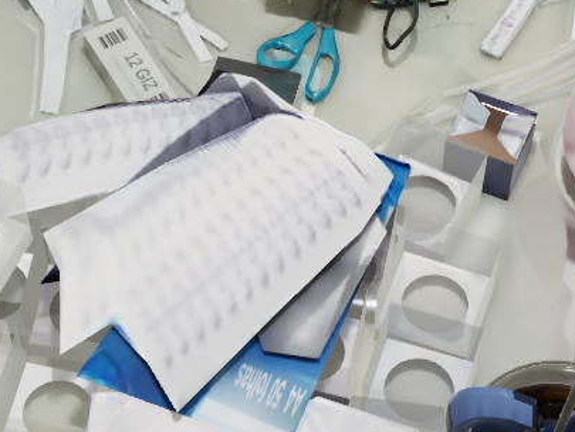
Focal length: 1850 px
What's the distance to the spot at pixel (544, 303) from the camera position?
Roughly 184 cm.

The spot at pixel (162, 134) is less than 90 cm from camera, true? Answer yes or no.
No.

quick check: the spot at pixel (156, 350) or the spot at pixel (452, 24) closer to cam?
The spot at pixel (156, 350).

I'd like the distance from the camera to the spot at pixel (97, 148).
Roughly 181 cm.

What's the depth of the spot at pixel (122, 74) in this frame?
Roughly 193 cm.

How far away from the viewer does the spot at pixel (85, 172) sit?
Roughly 180 cm.

